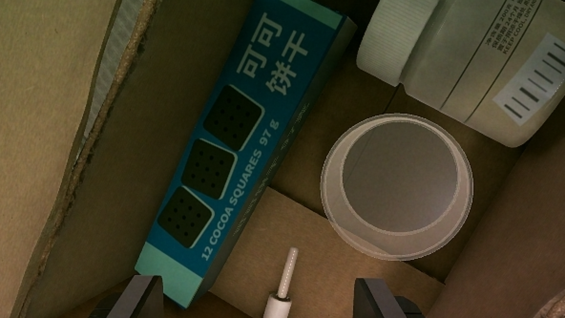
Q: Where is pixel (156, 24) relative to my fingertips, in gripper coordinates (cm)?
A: left: 4, up: 8, forward: 10
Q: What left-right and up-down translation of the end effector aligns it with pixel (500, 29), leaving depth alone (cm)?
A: right: 11, up: 8
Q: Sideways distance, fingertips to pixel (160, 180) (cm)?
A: left: 6
